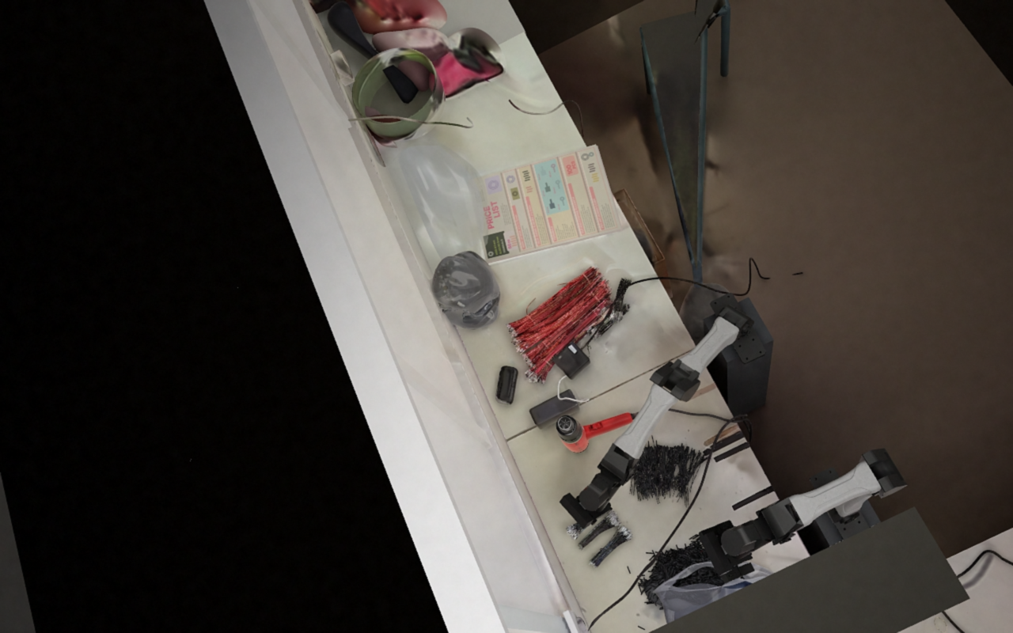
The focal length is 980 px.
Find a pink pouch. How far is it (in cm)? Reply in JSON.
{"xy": [489, 57], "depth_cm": 311.9}
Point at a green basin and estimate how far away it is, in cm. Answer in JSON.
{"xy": [369, 85], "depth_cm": 316.9}
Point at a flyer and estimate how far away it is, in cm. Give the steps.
Position in the image: (526, 208)
Endpoints: (488, 217), (610, 187)
Size in pixels = sqrt((610 - 488)^2 + (217 - 187)^2) = 126 px
True size ≈ 37.6 cm
Distance from the camera = focal length * true size / size in pixels = 980 * 37.6 / 126 = 292.4 cm
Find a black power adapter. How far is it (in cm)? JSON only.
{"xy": [566, 363], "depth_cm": 273.2}
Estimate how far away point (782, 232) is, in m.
3.539
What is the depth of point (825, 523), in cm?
248.7
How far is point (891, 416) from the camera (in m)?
3.255
